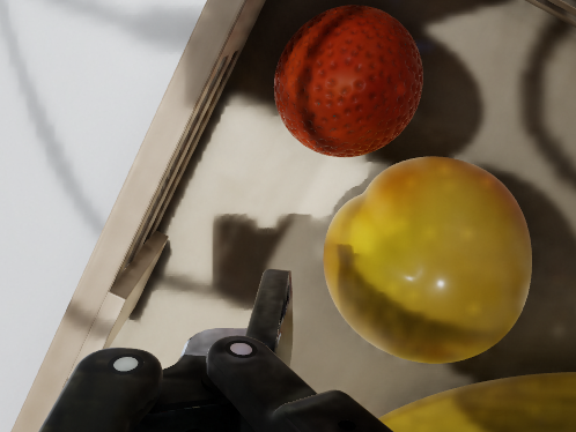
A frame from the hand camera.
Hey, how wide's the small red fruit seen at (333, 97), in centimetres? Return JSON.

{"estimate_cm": 4.1}

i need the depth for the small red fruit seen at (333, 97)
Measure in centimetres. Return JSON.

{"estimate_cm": 15.8}

